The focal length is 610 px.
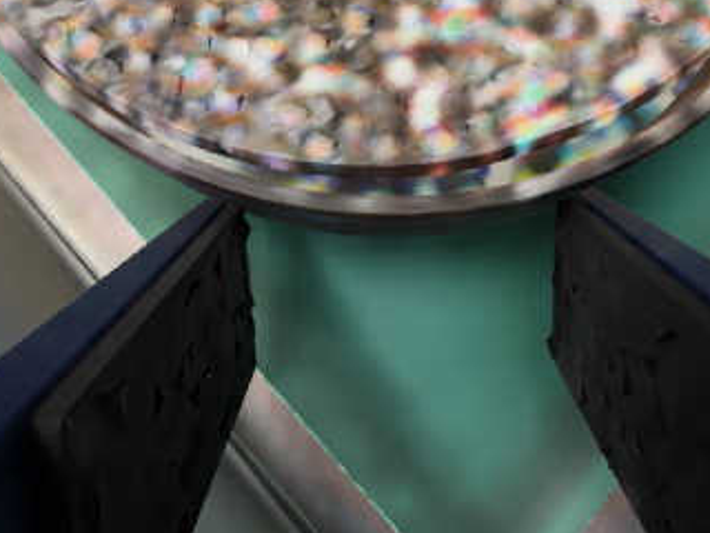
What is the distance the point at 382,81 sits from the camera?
7.2 cm

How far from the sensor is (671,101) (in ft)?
0.302

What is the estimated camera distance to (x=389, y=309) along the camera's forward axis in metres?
0.106

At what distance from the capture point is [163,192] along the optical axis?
10.9 cm

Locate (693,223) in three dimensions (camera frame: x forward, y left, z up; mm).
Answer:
(103, -60, 8)

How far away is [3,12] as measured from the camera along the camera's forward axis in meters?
0.079

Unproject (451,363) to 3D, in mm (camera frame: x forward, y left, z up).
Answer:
(104, -17, -15)

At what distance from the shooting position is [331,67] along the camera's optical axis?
0.073 m

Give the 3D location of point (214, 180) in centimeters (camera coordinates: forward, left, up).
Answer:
(7.6, 1.7, 1.1)

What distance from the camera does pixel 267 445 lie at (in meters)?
0.106

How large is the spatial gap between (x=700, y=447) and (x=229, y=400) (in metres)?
0.052

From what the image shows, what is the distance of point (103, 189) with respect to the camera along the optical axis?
4.33 inches

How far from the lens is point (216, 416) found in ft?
0.238
